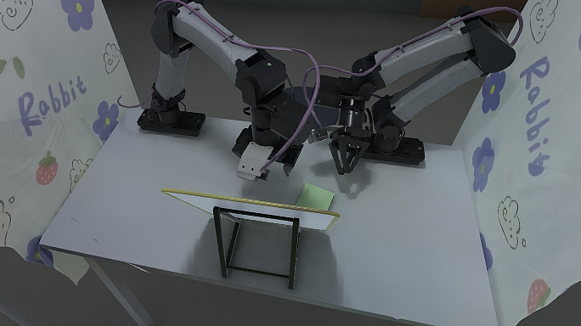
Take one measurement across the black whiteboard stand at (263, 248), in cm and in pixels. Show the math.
True span ≈ 15.8 cm
Edges: (217, 242), (297, 253)
Apparent span = sqrt((297 - 217)^2 + (253 - 242)^2) = 81 px
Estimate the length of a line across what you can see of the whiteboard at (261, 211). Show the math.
True span ≈ 28.8 cm
Edges: (178, 200), (335, 221)
Apparent span = sqrt((335 - 178)^2 + (221 - 200)^2) = 158 px
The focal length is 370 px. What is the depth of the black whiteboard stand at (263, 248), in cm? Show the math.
Distance from the camera = focal length * true span / apparent span = 370 * 15.8 / 81 = 72.2 cm
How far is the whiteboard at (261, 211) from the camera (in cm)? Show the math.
Distance from the camera = focal length * true span / apparent span = 370 * 28.8 / 158 = 67.4 cm
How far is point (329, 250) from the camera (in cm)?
85.6
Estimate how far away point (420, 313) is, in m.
0.754
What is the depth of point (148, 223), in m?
0.926
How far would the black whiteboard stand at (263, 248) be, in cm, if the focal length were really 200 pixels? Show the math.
Distance from the camera = focal length * true span / apparent span = 200 * 15.8 / 81 = 39.0 cm
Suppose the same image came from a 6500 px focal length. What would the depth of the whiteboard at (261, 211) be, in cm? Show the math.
Distance from the camera = focal length * true span / apparent span = 6500 * 28.8 / 158 = 1184.8 cm
